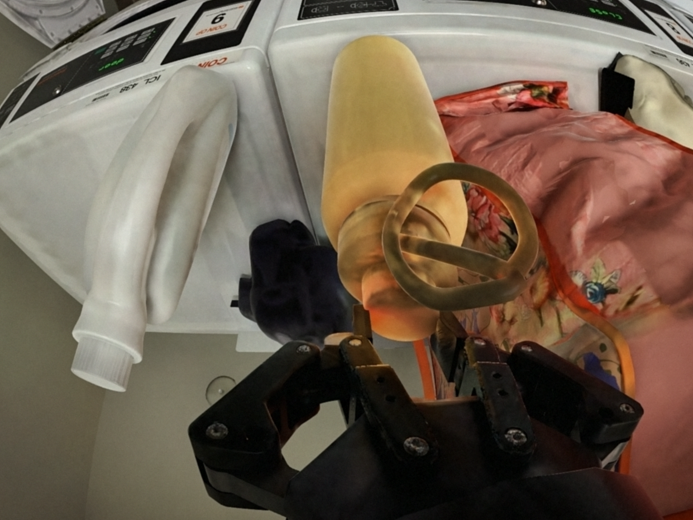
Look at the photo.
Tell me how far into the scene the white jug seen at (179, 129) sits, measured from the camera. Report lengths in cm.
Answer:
about 22.9 cm
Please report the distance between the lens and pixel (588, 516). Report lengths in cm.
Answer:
about 2.9 cm
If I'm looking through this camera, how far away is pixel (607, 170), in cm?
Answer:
about 20.6 cm
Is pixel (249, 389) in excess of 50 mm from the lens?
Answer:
yes
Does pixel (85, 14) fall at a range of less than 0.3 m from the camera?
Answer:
no
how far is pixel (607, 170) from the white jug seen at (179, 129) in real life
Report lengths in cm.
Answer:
about 32.0 cm
